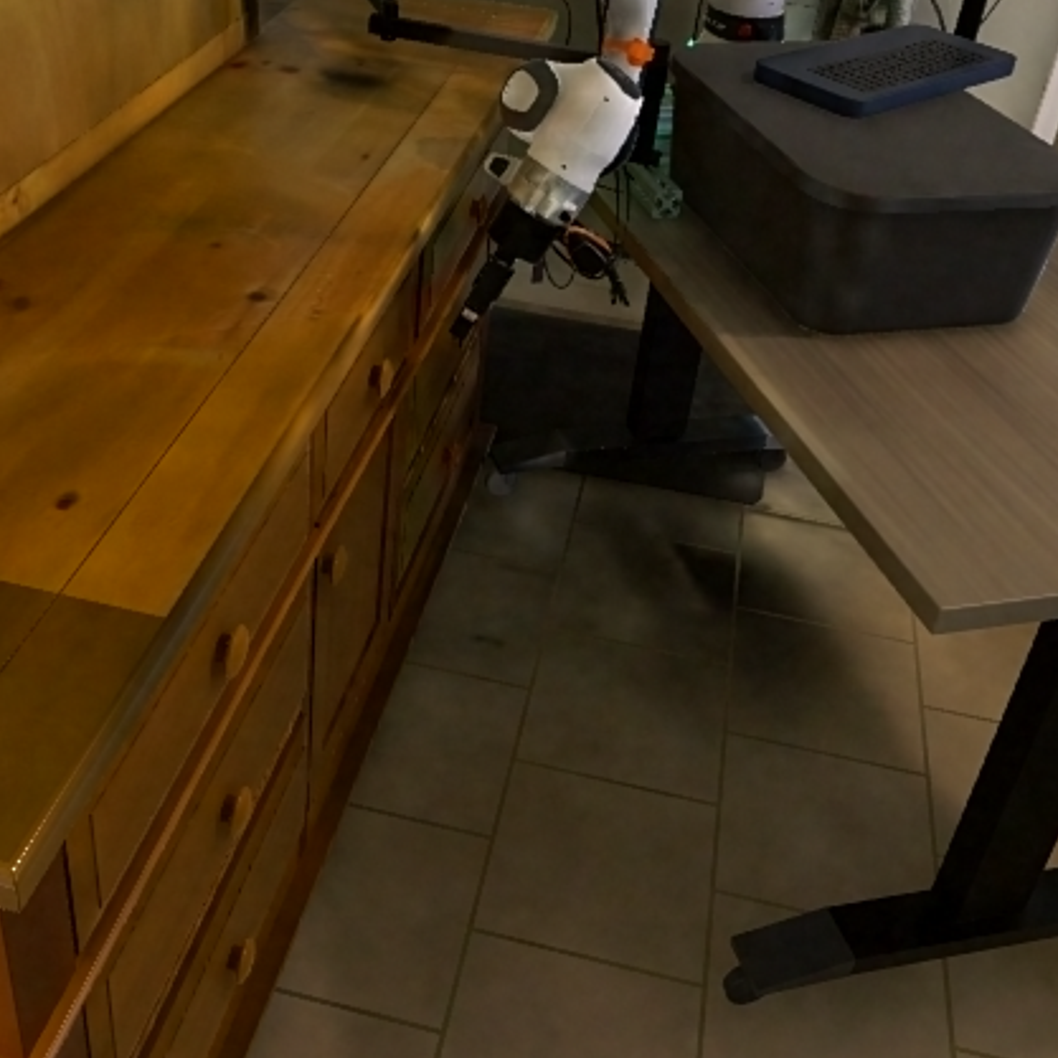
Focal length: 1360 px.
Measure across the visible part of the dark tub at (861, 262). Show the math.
True span ≈ 50.7 cm
Edge pixels: (672, 132), (1045, 268)
Apparent span = √((1045 - 672)² + (268 - 132)²) = 397 px
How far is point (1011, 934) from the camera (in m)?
1.647
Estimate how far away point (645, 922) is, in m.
1.763
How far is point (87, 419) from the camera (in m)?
1.118
